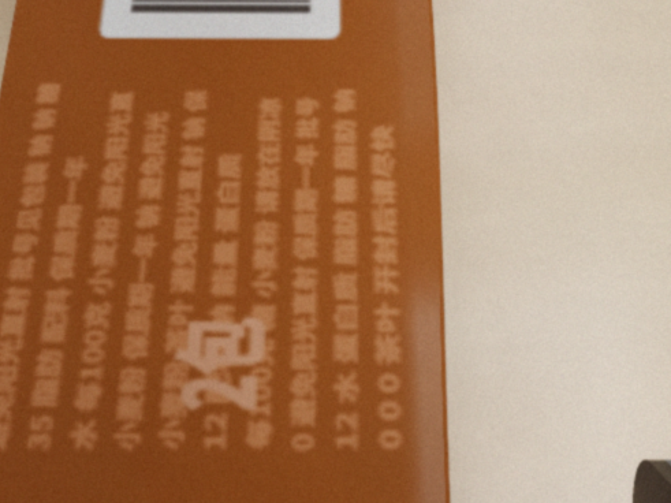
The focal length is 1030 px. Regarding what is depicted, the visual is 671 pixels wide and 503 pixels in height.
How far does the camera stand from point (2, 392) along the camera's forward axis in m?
0.101

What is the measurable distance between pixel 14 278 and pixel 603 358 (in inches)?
3.64

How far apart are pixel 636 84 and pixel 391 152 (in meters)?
0.087

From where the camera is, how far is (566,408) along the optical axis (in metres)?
0.156

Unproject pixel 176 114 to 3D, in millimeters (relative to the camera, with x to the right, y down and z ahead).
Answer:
(-18, -15, 117)

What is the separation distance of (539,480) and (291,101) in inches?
2.74

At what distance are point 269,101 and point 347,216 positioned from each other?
17 millimetres

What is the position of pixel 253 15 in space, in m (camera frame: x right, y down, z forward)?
(-0.010, -0.028, 0.123)

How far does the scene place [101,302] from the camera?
4.15 inches

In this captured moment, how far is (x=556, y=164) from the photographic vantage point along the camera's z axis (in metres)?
0.177

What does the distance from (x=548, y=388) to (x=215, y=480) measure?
7.5 cm

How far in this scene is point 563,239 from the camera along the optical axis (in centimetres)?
17.0

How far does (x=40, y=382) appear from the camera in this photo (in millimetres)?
101

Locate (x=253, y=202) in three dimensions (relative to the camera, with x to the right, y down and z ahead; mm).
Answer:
(-9, -5, 111)

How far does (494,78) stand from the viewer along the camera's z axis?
0.608ft

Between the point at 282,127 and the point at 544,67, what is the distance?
85 mm

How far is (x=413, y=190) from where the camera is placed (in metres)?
0.112

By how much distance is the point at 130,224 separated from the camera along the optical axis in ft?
0.360
